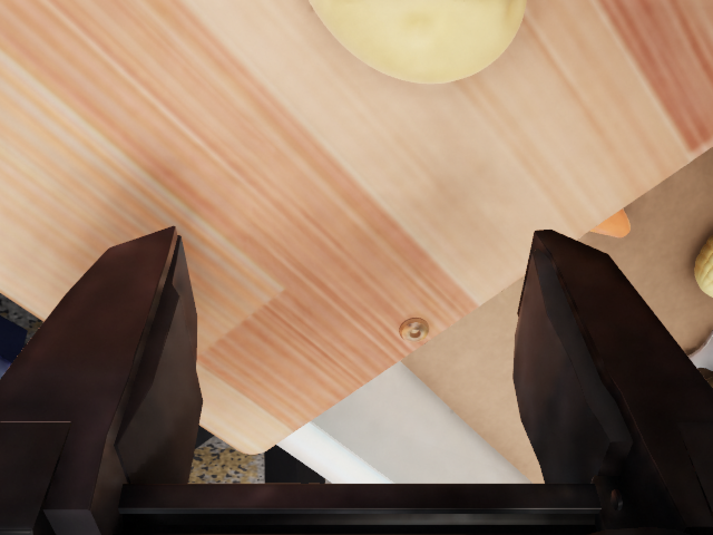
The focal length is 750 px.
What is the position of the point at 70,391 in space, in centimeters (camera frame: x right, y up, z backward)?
(-3.2, -1.4, -8.4)

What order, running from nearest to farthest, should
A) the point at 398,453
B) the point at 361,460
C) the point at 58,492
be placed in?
the point at 58,492, the point at 361,460, the point at 398,453

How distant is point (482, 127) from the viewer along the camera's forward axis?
6.11 inches

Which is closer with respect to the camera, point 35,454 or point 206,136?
point 35,454

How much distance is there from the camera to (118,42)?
0.137m

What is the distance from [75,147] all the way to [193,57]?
3.1 cm

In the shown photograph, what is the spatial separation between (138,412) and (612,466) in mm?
54

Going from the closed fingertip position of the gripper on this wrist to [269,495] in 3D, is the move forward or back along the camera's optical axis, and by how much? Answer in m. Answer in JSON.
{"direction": "back", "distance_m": 0.029}

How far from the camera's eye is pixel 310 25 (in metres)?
0.139

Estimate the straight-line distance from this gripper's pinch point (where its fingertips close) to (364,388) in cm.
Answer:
15.3

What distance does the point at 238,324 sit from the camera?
0.178 meters

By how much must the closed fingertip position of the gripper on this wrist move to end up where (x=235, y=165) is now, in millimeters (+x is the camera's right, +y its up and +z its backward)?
(-25, 25, -40)

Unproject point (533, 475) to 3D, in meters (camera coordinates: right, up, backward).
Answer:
(0.083, -0.098, -0.350)

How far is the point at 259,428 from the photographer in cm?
19.8

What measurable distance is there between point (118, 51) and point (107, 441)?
0.085 metres

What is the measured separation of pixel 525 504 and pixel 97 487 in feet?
0.151

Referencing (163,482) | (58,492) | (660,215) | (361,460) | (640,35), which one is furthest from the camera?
(660,215)

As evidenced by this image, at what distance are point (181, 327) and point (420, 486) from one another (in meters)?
0.039

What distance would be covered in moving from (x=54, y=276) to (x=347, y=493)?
0.348ft

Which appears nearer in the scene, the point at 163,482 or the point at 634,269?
the point at 163,482

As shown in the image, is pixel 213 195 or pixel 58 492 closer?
pixel 58 492

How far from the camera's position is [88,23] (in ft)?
0.443

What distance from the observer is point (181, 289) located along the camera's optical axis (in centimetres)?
10.9

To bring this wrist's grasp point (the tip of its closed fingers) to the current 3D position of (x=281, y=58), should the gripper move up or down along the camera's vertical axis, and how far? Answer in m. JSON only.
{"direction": "up", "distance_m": 0.044}

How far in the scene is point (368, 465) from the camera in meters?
0.229

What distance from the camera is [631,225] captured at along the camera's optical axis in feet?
0.947

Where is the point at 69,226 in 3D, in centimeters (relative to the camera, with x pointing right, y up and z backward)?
(-6.1, 0.9, -15.8)
